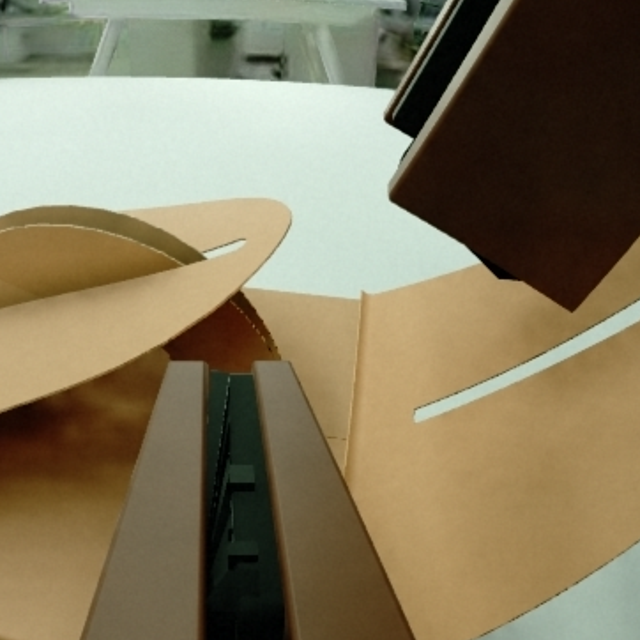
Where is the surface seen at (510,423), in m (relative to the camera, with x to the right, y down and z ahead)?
(0.027, 0.015, 0.091)

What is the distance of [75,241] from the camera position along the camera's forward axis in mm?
91

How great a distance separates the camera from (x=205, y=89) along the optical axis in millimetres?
664

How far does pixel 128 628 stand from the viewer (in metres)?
0.035

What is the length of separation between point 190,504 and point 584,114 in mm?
52

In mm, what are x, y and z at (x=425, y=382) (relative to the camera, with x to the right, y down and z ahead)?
(18, 11, 111)

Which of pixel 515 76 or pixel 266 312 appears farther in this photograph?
pixel 266 312

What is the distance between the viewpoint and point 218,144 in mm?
501

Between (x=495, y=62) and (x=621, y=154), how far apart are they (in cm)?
1.7

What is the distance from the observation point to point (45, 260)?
9.4cm

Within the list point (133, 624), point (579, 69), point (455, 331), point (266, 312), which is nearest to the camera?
point (133, 624)

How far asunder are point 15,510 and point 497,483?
68 millimetres

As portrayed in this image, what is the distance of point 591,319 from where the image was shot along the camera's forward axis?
0.096 m

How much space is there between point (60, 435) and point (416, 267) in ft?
0.876

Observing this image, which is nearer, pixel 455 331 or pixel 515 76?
pixel 515 76

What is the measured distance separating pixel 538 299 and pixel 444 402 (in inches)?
5.83

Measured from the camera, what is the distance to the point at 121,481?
95 mm

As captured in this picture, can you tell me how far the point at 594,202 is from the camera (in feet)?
0.219

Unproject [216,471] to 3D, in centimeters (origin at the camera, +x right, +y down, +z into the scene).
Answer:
(-0.8, 1.2, 5.3)

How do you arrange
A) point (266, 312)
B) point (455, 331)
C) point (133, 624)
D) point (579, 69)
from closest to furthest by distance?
1. point (133, 624)
2. point (579, 69)
3. point (455, 331)
4. point (266, 312)

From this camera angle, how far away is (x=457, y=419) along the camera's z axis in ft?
0.324

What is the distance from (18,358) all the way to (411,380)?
0.212 feet
